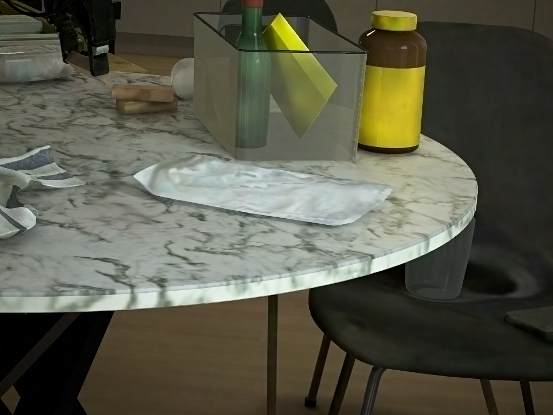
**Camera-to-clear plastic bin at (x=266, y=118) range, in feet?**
6.5

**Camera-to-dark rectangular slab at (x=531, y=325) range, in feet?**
7.6

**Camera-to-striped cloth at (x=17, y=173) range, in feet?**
5.8

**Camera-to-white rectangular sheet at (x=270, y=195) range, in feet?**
5.9

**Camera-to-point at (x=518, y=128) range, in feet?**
8.6

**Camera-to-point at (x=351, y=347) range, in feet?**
7.4

